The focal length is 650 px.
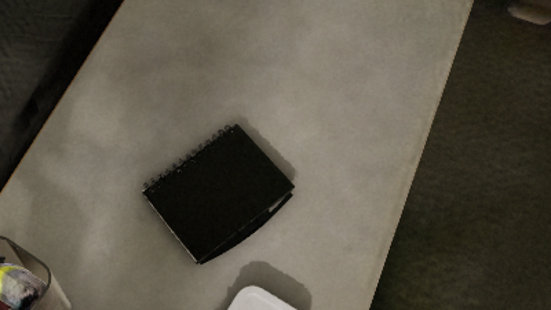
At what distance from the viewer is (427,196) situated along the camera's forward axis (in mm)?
1479

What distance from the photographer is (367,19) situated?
1122mm

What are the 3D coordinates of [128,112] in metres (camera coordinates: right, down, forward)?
(-0.232, -0.068, 1.014)

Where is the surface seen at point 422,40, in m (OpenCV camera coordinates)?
(0.242, -0.191, 1.111)

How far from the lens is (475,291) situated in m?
1.397

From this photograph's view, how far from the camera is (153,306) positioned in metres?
0.891

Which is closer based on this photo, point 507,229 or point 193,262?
point 193,262

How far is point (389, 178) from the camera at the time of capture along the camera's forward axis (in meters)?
0.999

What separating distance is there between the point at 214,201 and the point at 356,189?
8.38 inches

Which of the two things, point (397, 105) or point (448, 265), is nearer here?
point (397, 105)

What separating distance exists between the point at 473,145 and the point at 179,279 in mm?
880

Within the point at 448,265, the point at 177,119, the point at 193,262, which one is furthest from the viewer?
the point at 448,265

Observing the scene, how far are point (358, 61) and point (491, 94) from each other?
2.095ft

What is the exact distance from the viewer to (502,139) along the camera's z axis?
1.553m

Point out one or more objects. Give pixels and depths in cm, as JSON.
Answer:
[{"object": "black spiral notebook", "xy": [236, 201], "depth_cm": 94.0}]

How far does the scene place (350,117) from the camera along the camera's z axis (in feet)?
3.408

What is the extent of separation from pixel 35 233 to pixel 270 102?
410 mm

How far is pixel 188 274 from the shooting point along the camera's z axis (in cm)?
91.3
